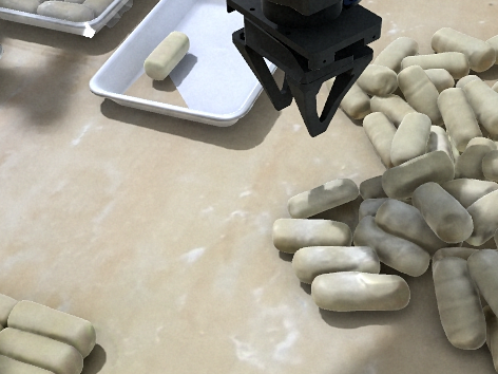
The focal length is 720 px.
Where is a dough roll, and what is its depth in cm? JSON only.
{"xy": [312, 201], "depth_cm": 59.0}
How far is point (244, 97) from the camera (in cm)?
71.9
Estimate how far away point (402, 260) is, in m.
0.546
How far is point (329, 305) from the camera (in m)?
0.526
